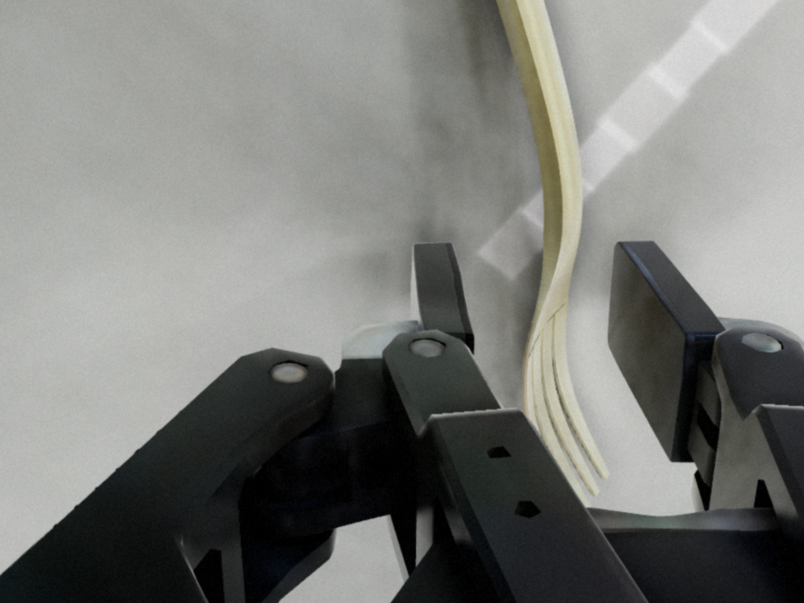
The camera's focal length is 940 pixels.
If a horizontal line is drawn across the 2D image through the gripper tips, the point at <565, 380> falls below it.
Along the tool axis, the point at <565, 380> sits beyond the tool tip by 7 millimetres.
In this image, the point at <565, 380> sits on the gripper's right.
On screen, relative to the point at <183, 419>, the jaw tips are higher.
